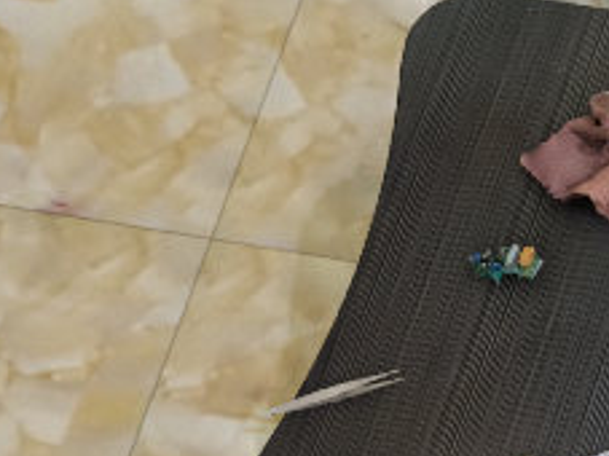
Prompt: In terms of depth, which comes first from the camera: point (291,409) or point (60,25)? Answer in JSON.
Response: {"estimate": "point (291,409)"}

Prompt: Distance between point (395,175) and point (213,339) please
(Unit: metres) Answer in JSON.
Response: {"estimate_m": 0.32}

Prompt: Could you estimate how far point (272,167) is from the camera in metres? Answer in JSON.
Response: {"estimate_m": 4.31}

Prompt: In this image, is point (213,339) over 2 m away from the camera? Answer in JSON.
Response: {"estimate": true}

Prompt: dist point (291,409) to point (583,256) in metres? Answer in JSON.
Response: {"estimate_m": 0.26}

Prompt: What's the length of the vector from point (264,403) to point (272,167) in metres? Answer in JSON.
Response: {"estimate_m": 0.25}

